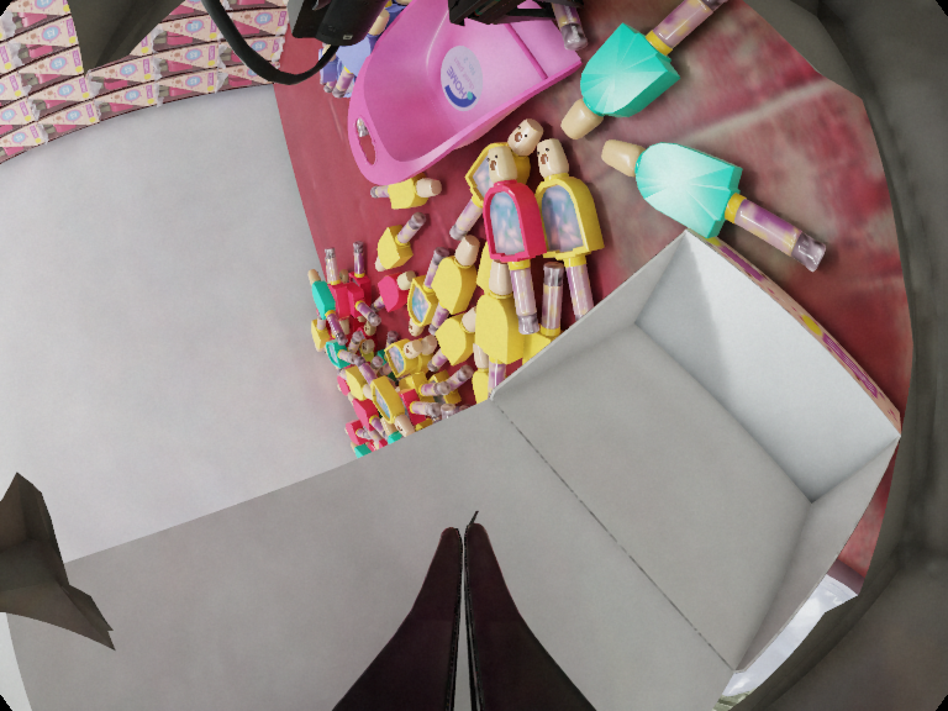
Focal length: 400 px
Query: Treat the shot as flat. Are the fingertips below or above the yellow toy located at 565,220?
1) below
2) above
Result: 1)
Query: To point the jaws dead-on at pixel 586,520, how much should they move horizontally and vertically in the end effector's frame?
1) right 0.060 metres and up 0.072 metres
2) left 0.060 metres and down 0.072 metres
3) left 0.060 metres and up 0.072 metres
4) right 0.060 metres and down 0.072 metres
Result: 4)
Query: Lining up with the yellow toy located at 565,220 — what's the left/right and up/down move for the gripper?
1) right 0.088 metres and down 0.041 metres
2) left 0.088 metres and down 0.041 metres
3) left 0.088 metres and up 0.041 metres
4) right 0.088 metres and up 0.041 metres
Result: 4)
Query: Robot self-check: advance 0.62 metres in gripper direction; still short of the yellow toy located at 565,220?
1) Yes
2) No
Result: 2)
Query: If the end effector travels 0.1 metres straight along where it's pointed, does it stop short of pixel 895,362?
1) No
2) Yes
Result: 1)
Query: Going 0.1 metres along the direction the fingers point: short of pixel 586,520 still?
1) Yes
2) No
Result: 2)
